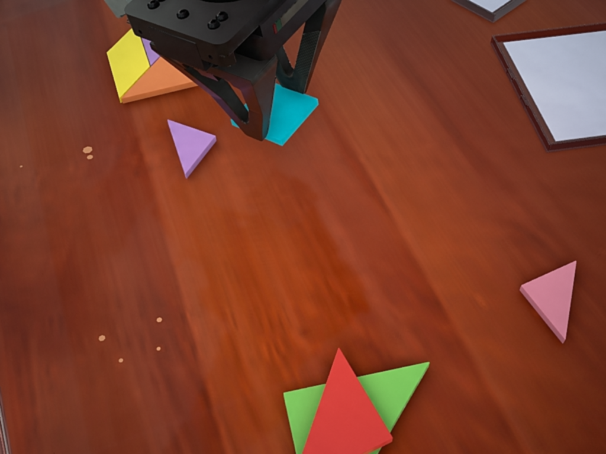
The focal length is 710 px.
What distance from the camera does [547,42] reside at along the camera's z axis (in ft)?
1.699

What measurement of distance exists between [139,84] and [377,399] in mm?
280

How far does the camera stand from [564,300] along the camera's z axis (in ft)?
1.235

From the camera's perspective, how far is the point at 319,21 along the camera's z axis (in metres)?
0.370

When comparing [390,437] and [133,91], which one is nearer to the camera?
[390,437]

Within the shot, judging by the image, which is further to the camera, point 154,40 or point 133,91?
point 133,91

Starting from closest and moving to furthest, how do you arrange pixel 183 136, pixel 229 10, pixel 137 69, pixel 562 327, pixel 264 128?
pixel 229 10 → pixel 562 327 → pixel 264 128 → pixel 183 136 → pixel 137 69

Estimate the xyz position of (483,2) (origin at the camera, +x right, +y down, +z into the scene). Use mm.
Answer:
(140, -175, 549)

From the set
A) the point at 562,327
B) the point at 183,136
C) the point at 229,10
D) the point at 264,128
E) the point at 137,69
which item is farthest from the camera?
the point at 137,69

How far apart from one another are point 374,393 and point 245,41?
18.1cm

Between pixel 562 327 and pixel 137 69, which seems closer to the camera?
pixel 562 327

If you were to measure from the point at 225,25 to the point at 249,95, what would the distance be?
44 mm

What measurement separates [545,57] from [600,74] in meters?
0.039

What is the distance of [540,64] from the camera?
50.3 centimetres

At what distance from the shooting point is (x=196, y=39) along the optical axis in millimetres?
315

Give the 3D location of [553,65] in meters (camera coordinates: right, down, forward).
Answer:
(0.178, -0.115, 0.502)

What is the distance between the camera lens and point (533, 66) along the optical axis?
0.502 metres

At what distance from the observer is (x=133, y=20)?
336mm

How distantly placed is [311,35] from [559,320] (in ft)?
0.657

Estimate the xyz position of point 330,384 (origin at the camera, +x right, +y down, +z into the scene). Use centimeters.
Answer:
(1.3, 7.7, 34.4)

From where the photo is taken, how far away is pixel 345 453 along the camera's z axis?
32.3cm

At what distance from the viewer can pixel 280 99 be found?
1.391 feet
